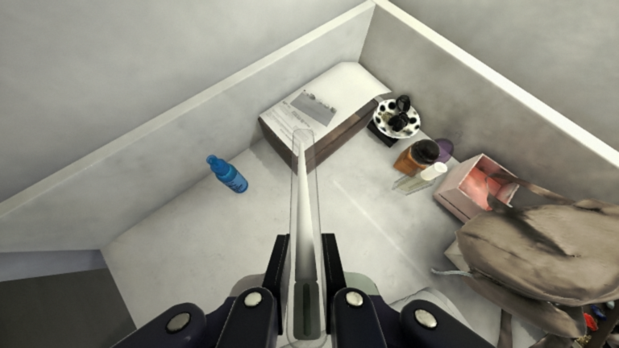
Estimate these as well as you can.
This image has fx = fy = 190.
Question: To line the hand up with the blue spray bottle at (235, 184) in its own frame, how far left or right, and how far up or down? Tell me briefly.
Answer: Shift 12.1 cm left and 2.3 cm down.

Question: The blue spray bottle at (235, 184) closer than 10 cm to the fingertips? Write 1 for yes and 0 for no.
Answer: 0

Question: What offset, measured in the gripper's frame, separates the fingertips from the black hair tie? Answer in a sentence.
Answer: Relative to the gripper's fingertips, the black hair tie is positioned 19.2 cm right, 8.5 cm up and 29.7 cm forward.

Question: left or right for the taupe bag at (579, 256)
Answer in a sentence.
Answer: To center on the taupe bag at (579, 256), the arm must translate right.

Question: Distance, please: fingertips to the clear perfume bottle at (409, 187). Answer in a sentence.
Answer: The clear perfume bottle at (409, 187) lies roughly 29.3 cm from the fingertips.

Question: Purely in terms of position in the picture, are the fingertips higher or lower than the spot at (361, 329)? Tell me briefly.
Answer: In the picture, the fingertips appear higher than the spot at (361, 329).

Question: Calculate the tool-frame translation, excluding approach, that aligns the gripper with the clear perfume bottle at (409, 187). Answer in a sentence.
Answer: It's 17.9 cm right and 3.4 cm down in the gripper's frame.

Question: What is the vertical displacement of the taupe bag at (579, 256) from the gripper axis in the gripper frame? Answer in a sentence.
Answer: Relative to where the jaws point in the wrist view, the taupe bag at (579, 256) is 6.8 cm down.

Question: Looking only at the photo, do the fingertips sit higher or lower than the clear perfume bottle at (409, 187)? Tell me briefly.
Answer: The fingertips are lower in the photo.

